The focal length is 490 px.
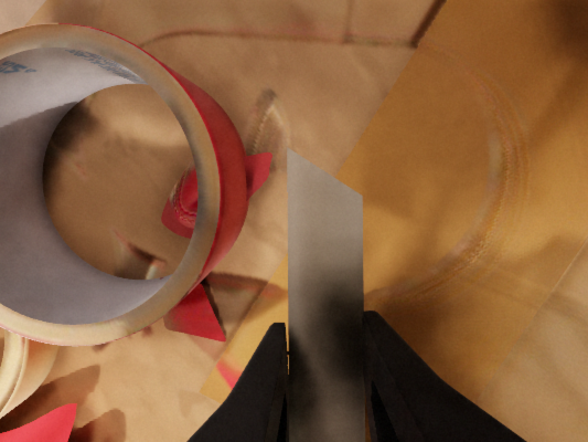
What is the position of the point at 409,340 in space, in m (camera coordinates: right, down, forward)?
(0.043, 0.045, 0.181)

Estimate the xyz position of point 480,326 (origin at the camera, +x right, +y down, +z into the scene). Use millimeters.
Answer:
(69, 39, 179)

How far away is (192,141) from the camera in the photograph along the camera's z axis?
129 mm

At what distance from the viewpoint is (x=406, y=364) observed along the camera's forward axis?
81 mm

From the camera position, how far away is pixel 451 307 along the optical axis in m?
0.179

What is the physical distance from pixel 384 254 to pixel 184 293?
0.255ft

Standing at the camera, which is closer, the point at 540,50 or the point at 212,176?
the point at 212,176

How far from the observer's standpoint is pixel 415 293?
0.179m

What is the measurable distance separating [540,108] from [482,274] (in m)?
0.061

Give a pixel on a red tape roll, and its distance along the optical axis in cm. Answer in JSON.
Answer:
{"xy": [19, 86], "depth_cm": 15.0}

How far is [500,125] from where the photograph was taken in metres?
0.171

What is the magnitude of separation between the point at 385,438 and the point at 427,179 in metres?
0.103

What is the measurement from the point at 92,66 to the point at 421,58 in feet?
0.359

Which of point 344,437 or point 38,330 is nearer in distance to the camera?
point 344,437

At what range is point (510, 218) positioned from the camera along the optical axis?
0.174 m

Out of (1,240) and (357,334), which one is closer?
(357,334)

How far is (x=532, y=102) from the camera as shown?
0.554 ft

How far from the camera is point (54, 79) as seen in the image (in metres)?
0.157
